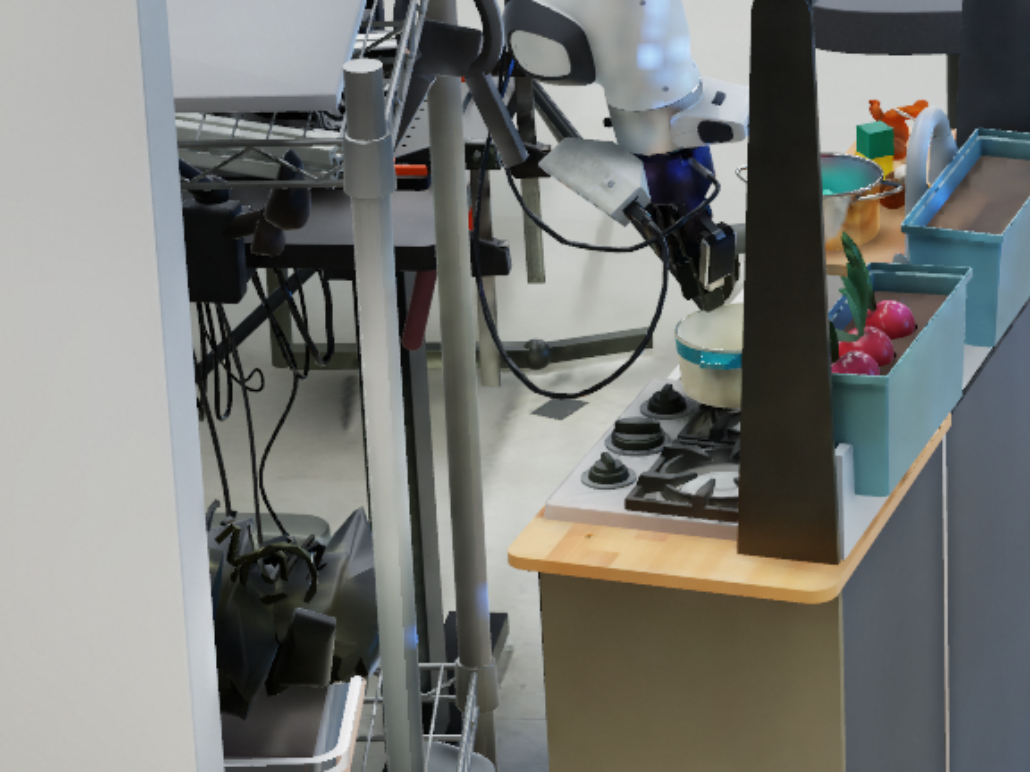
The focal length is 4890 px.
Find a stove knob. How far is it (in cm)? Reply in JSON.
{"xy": [633, 435], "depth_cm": 439.5}
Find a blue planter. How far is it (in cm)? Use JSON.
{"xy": [1004, 193], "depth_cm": 459.6}
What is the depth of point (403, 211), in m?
4.633
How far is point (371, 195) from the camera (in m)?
3.061
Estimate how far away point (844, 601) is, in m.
4.223
